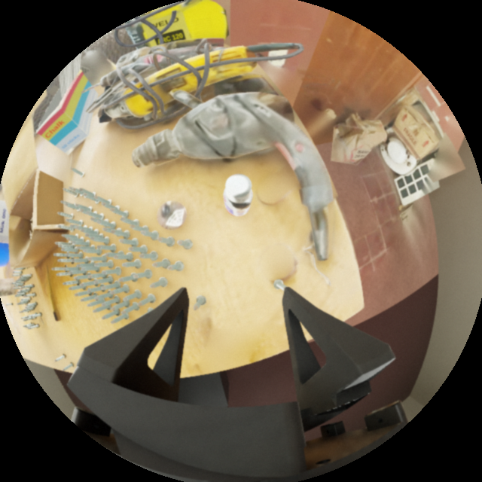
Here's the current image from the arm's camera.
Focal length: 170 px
**Question:** Left of the end effector or right of it, where's the spot at pixel (223, 66)?
**Answer:** It's left for the spot at pixel (223, 66).

**Question:** How much does the wrist need to advance for the fingertips to be even with the small bottle near (238, 208)?
**Answer:** 4 in along the approach axis.

**Question:** How far must I translate sideways so my jaws align with the power tool equipment near (201, 82)?
**Answer:** About 2 in left, I think.

**Question:** How big a vertical shift, in the end effector's frame, aims the gripper at the grey drill near (215, 136)?
**Answer:** 4 in up relative to the gripper axis.

**Question:** What is the distance that the fingertips are from the spot at pixel (239, 181)?
**Answer:** About 4 in.

